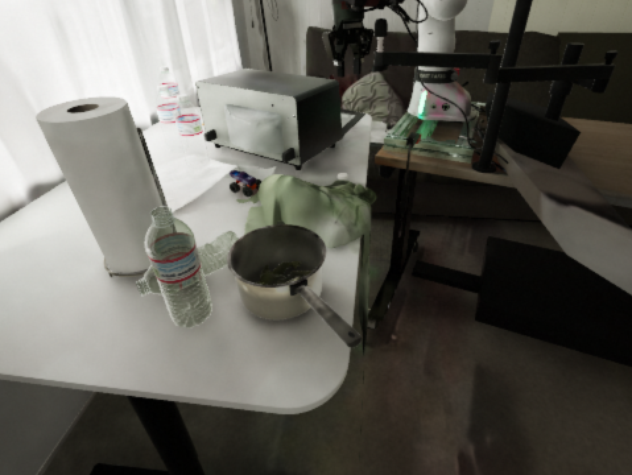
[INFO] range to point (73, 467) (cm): 113.7
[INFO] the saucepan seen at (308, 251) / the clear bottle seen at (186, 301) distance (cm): 21.3
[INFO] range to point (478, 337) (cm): 143.1
